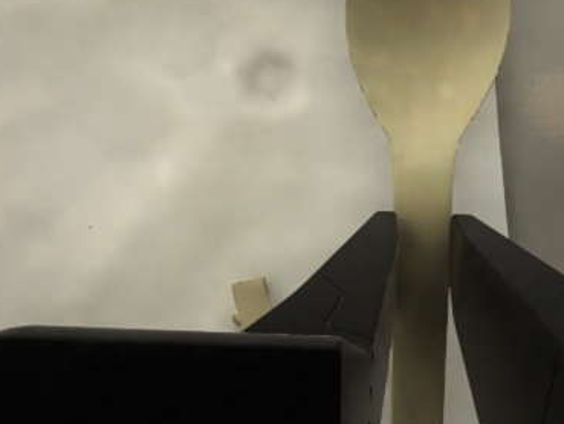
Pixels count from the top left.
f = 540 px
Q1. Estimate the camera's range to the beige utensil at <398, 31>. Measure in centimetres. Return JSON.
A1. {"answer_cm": 11.8}

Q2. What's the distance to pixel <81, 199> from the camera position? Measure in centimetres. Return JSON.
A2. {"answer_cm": 17.1}

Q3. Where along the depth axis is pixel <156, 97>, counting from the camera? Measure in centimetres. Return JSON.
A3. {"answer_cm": 16.9}

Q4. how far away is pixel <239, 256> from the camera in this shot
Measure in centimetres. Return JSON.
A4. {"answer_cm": 16.4}

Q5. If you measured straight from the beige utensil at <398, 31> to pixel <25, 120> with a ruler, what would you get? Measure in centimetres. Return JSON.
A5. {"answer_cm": 11.8}

